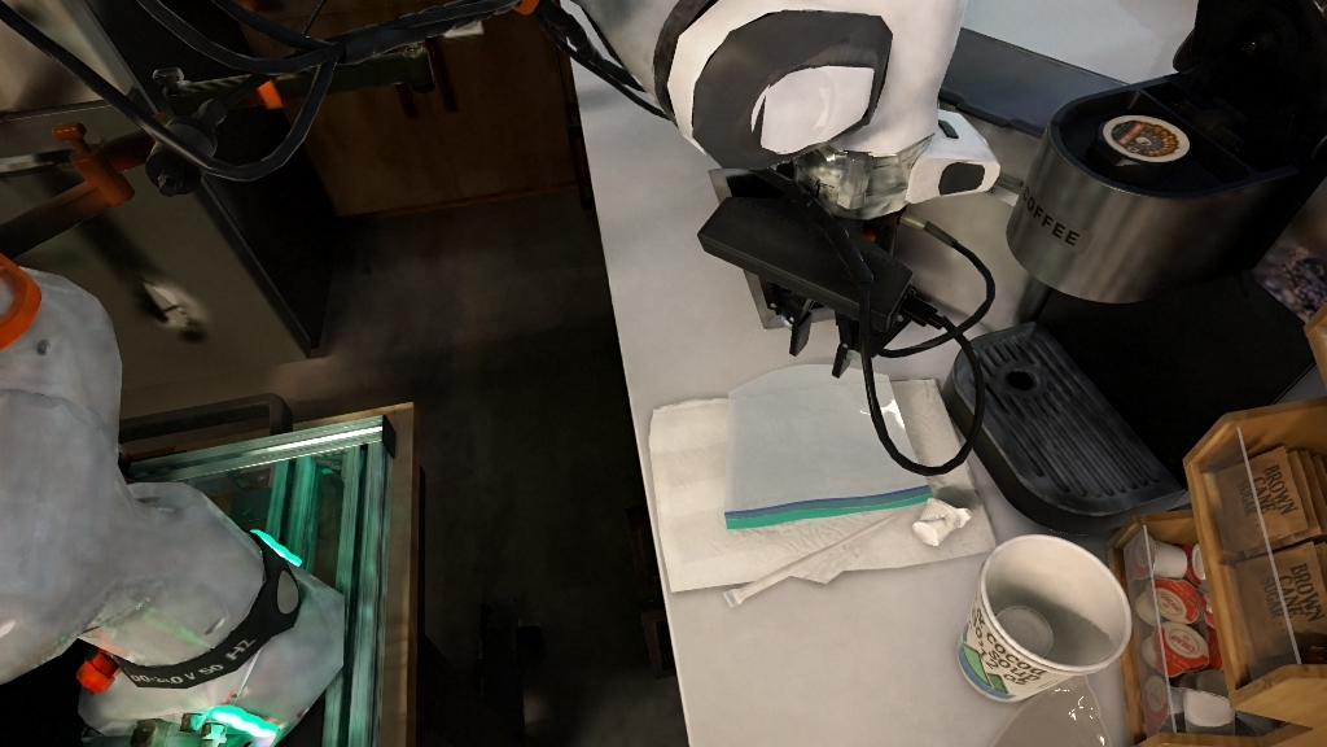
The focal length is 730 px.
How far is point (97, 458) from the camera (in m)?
0.40
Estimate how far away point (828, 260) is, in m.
0.44
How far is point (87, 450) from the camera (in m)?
0.39
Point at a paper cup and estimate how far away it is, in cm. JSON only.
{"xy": [1076, 610], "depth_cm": 50.3}
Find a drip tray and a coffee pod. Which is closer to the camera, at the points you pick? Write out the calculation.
Drip tray: pixel (1094, 471), depth ≈ 60.7 cm
Coffee pod: pixel (1137, 129), depth ≈ 48.1 cm
Compare the depths: 48.1 < 60.7
Closer to the camera: coffee pod
